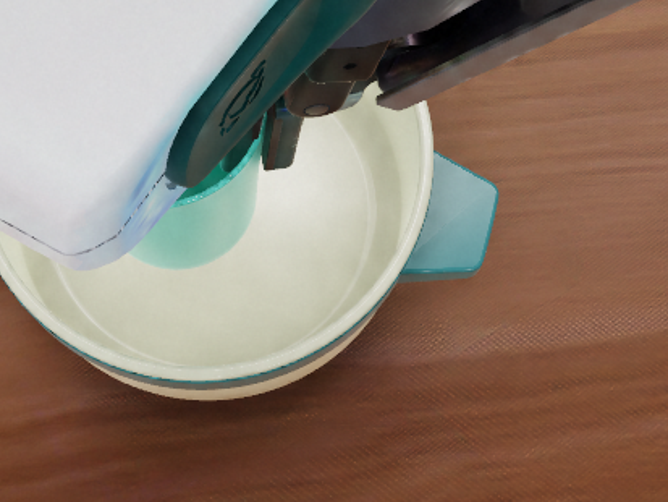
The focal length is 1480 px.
What's the range from the camera to the spot at pixel (x=165, y=188)?
Answer:
13.0 centimetres.
Give me the range from the camera to the spot at pixel (x=411, y=238).
Answer:
39.4 centimetres.
Which is at a greater distance from the camera, the spot at pixel (x=41, y=408) or the spot at pixel (x=257, y=125)?
Answer:
The spot at pixel (x=41, y=408).
Please give distance of the spot at pixel (x=411, y=238) from the spot at pixel (x=41, y=408).
Answer:
12.6 centimetres.
How far off is the spot at pixel (x=63, y=370) from whoever took this picture?
Answer:
44.1 centimetres.
the camera and the spot at pixel (x=89, y=472) more than 73 centimetres apart? Answer yes or no.
Answer:
No.
Quick sanity check: the spot at pixel (x=455, y=472) more than 100 centimetres out from the camera? Answer yes or no.
Answer:
No.
